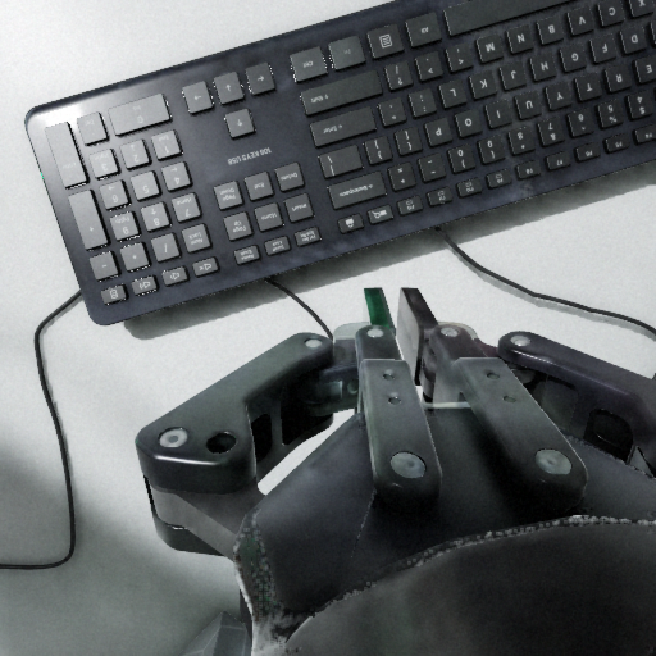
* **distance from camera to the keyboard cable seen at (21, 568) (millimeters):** 317
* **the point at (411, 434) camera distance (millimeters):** 82
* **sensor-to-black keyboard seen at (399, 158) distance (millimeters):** 270
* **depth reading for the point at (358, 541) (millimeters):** 68
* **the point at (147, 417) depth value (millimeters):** 308
